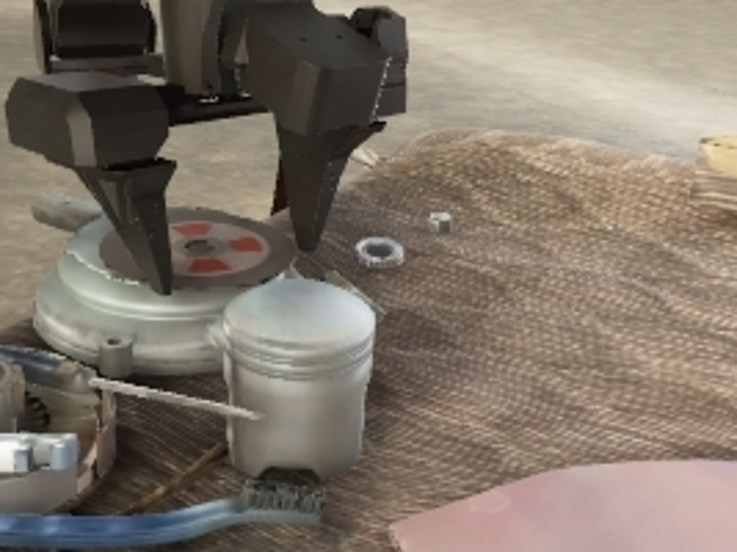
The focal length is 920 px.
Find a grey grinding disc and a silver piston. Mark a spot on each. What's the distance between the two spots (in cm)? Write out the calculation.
Grey grinding disc: pixel (238, 247), depth ≈ 48.5 cm
Silver piston: pixel (316, 354), depth ≈ 36.1 cm
Offset in the image plane ≈ 8.2 cm
Depth offset = 48.5 - 36.1 = 12.4 cm
Total distance = √(offset in the image plane² + depth offset²) = √(8.2² + 12.4²) = 14.9 cm
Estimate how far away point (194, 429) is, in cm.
41.3
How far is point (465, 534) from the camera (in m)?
0.346
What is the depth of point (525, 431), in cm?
43.0
